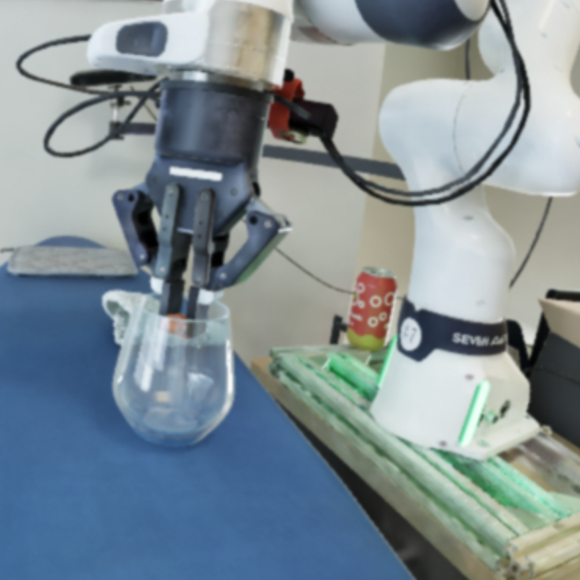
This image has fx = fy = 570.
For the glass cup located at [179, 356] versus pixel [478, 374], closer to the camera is the glass cup located at [179, 356].
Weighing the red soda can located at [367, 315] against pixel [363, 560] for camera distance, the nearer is pixel [363, 560].
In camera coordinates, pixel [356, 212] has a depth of 1456 mm.
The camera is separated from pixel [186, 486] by 365 mm.
